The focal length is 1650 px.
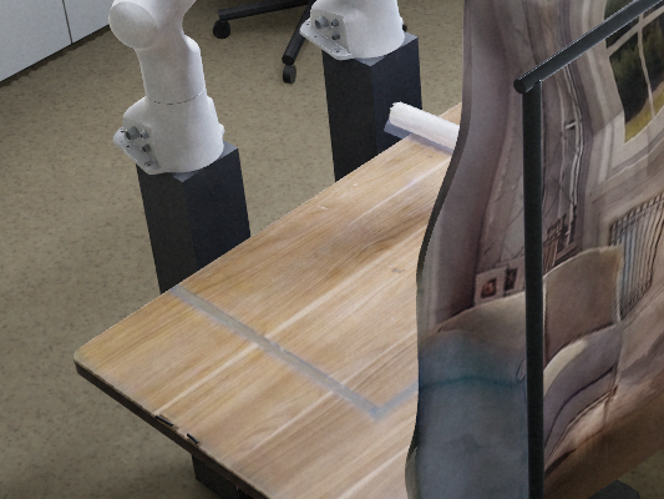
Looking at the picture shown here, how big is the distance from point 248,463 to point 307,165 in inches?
86.41

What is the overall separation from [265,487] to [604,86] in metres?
0.782

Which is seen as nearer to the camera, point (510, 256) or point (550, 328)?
point (510, 256)

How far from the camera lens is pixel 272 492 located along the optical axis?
2.387 m

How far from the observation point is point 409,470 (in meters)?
2.110

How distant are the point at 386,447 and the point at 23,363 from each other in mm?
1768

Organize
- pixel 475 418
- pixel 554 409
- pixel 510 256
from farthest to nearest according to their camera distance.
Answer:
pixel 554 409
pixel 475 418
pixel 510 256

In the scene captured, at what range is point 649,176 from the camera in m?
2.185

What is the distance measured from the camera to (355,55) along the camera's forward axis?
10.859 feet

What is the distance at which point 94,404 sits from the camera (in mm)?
3861

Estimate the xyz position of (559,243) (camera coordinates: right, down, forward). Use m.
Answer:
(0.285, -0.007, 2.066)

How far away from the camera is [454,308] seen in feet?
6.546

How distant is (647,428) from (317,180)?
2.101m

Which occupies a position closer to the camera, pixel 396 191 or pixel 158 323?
pixel 158 323

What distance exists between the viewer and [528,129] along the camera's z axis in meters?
1.839

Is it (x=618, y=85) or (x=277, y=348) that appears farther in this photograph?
(x=277, y=348)

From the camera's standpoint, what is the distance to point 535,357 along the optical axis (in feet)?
6.712

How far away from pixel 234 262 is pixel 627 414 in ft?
2.425

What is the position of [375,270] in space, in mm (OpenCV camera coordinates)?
(73, 34, 2771)

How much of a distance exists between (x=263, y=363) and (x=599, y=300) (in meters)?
0.613

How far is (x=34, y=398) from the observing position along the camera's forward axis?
3.896 metres

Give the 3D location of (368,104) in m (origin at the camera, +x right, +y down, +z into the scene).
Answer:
(0.073, -0.295, 3.356)

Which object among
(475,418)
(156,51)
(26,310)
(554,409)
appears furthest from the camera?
(26,310)
